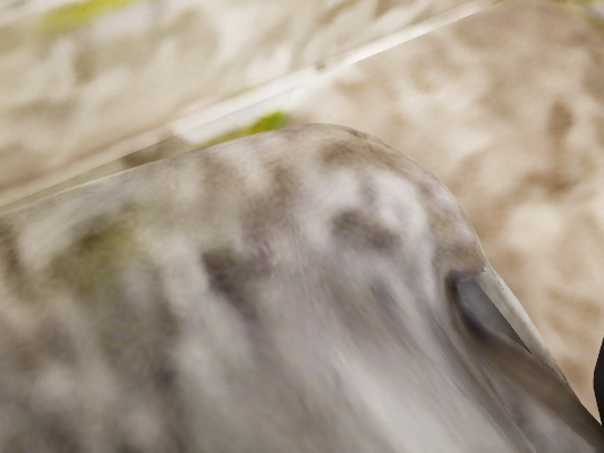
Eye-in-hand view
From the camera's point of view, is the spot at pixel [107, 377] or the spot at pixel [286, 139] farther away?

spot at pixel [286, 139]

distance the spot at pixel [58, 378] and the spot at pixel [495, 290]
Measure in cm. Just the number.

5.5

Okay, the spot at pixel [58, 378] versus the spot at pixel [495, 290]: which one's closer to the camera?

spot at pixel [58, 378]

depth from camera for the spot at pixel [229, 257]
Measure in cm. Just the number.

9.1

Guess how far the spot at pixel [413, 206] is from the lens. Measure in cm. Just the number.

9.9

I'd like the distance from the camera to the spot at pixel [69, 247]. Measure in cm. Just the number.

9.3

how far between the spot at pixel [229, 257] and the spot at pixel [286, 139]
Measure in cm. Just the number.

2.0

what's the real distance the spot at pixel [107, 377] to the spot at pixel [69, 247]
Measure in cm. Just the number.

2.0

